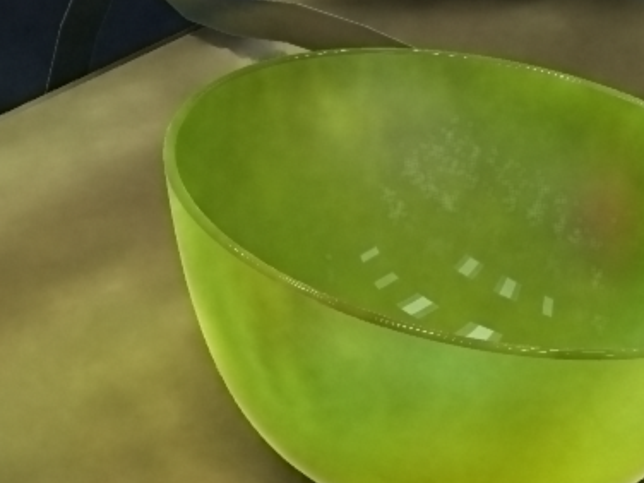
What's the range from the camera to the yellow green bowl at column 468, row 363? In centimeters, please. A rough figure will do.
49cm
I want to know how far the surface at column 564, row 77 is from the camera. In centimeters, please. A rough figure will do.
59cm
From where this photo was taken, how far away is the surface at column 355, row 76? In centimeters, please. A rough figure will do.
59cm
Less than 32cm between the lens and the surface at column 552, row 351?
no
I want to know how far the surface at column 304, row 129 is from the camera. In centimeters, please. A rough figure will do.
58cm
Estimate the distance from the camera to the surface at column 396, row 225. In centimeters, please. A rough figure will do.
59cm
How far back from the lens is the surface at column 562, row 230? In centimeters, please. A rough figure will do.
59cm
